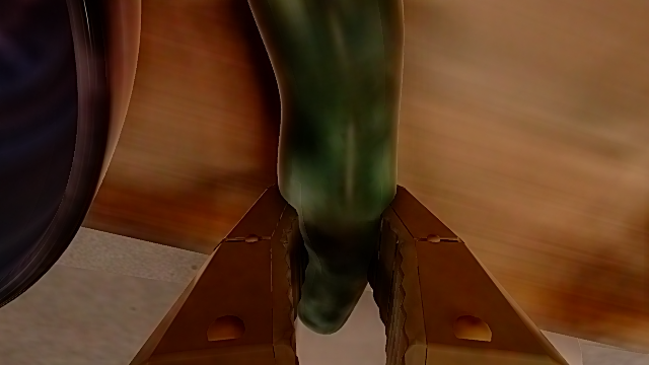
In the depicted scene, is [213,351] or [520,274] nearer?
[213,351]

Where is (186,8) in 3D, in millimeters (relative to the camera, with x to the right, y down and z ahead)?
(-40, -50, 125)

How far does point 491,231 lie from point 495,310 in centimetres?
9.5

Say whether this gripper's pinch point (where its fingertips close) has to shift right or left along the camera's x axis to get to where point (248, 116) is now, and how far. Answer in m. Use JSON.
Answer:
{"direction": "left", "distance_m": 0.029}

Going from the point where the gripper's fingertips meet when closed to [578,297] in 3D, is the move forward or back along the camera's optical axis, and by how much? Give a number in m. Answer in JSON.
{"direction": "forward", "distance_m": 0.042}

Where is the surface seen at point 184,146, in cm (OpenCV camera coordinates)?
(-4.9, -1.2, 15.0)

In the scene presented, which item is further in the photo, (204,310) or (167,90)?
(167,90)

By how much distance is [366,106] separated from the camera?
3.97 inches

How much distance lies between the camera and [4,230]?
0.330 ft

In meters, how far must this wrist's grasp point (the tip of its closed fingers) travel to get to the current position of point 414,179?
0.030

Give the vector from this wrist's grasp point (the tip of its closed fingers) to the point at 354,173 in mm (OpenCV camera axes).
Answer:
(3, -9, -42)

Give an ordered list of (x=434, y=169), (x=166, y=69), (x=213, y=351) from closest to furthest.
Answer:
(x=213, y=351) < (x=166, y=69) < (x=434, y=169)

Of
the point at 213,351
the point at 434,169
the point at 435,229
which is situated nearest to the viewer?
the point at 213,351

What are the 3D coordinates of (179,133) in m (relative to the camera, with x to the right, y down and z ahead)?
(-0.049, -0.017, 0.147)

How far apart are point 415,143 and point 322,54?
0.068 metres

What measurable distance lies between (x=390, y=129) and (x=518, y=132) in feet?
0.201

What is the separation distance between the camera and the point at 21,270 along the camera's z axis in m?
0.078

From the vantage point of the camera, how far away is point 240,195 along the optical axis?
161 mm

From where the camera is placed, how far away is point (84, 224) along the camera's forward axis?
16.9 cm

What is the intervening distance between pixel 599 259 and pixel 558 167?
0.176 ft

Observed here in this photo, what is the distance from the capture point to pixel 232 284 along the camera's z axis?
8.9cm

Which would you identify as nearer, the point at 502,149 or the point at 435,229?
the point at 435,229

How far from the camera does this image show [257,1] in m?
0.092

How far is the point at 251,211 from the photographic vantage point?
0.117 metres

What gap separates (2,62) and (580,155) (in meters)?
0.185

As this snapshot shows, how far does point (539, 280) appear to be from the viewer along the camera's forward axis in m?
0.186

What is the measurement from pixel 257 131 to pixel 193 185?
0.033 metres
